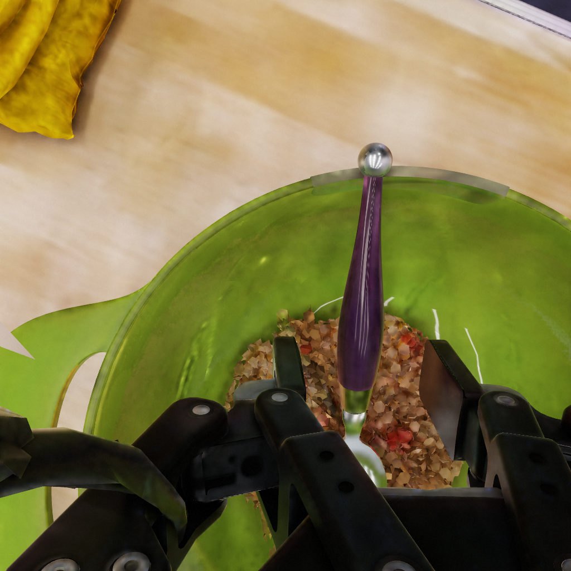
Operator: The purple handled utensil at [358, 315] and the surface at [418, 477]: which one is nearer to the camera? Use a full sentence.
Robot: When the purple handled utensil at [358, 315] and the surface at [418, 477] are compared by distance to the camera, the closer is the purple handled utensil at [358, 315].
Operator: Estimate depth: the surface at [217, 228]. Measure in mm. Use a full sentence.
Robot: The z-distance from the camera to the surface at [217, 228] is 151 mm.
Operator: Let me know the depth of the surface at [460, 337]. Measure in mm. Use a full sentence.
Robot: The surface at [460, 337] is at a depth of 224 mm.
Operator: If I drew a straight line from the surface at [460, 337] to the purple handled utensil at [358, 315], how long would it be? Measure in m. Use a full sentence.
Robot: The surface at [460, 337] and the purple handled utensil at [358, 315] are 0.080 m apart.
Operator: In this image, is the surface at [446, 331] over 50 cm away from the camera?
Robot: No.
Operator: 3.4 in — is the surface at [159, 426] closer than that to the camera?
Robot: No.
